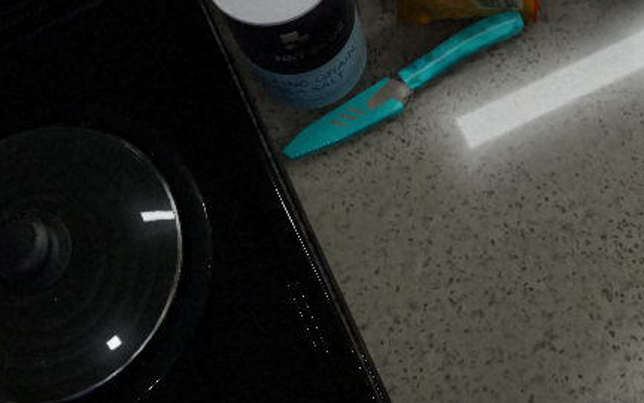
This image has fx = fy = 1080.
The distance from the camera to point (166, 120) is 74.8 centimetres.
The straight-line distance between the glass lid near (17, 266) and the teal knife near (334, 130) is 24.0 centimetres.
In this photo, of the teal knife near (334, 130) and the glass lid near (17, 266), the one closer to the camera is the glass lid.
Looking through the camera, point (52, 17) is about 77.9 centimetres away.
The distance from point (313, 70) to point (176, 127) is 10.3 centimetres.
